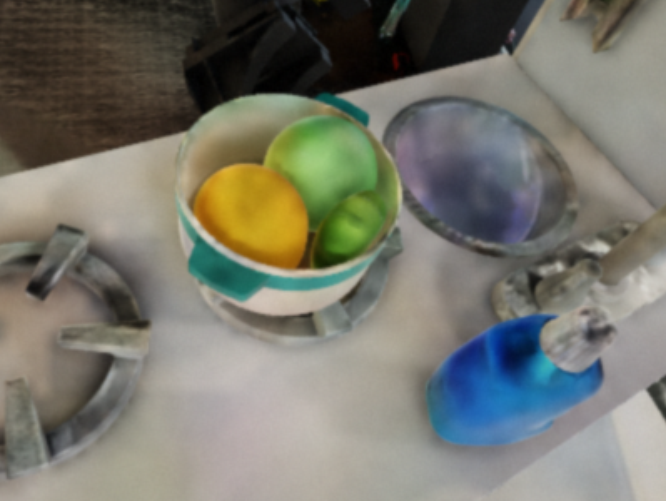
Q: i need the depth for the blue detergent bottle seen at (479, 406)
[1] 1159 mm [2] 281 mm [3] 451 mm [4] 723 mm
A: [2]
Q: How far is the spot at pixel (448, 304) from me, looking through this camera?
[1] 266 mm [2] 384 mm
A: [2]
Q: How far from the camera would you say the spot at pixel (588, 82) is?
[1] 743 mm [2] 493 mm
A: [2]
Q: What's the camera depth reading for the sink basin seen at (488, 206)?
[1] 518 mm [2] 1042 mm
A: [1]
Q: Which sits closer to the camera, the spot at pixel (281, 488) or the spot at pixel (227, 152), in this frame?
[1] the spot at pixel (281, 488) [2] the spot at pixel (227, 152)
A: [1]
Q: Which is nearer to the camera, would you say: the spot at pixel (129, 156) or the spot at pixel (498, 219)?
[1] the spot at pixel (498, 219) [2] the spot at pixel (129, 156)
A: [2]
